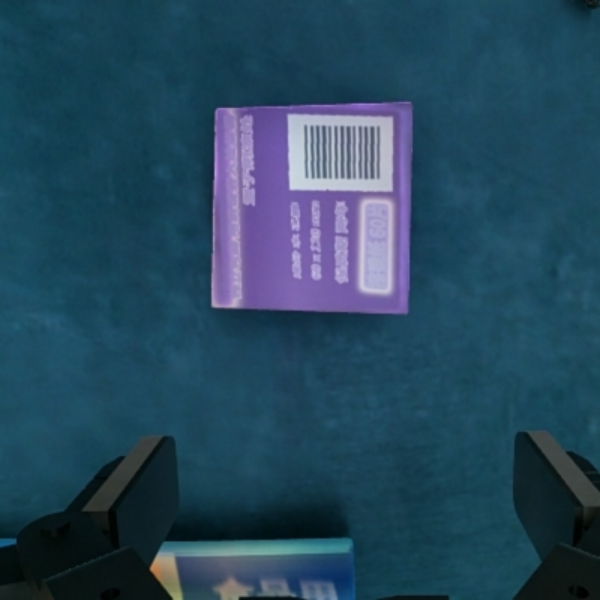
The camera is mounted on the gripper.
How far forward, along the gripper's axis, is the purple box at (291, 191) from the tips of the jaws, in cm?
Approximately 4.8 centimeters.
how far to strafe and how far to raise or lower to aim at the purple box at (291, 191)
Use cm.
1.7 centimeters left and 6.9 centimeters up, roughly.
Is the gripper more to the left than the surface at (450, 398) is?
Yep.
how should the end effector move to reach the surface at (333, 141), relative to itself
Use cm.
Looks like 0.4 centimeters left, 8.5 centimeters up and 4.8 centimeters forward.
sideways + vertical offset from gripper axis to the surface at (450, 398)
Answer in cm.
To line the gripper up with the surface at (450, 398) in its own frame, it should move 4.6 centimeters right and 1.9 centimeters down.
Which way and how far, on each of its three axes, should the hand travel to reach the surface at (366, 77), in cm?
The move is 0.8 centimeters right, 11.3 centimeters up and 9.4 centimeters forward.
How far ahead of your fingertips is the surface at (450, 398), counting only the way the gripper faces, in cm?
Roughly 9.5 centimeters ahead of the tips.
